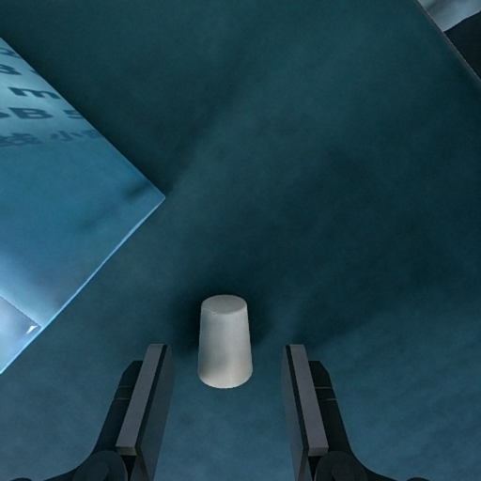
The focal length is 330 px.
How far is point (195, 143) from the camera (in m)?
0.11
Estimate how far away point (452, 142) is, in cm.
10.6
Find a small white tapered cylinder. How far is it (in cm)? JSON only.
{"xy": [229, 355], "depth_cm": 11.3}
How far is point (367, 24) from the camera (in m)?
0.10
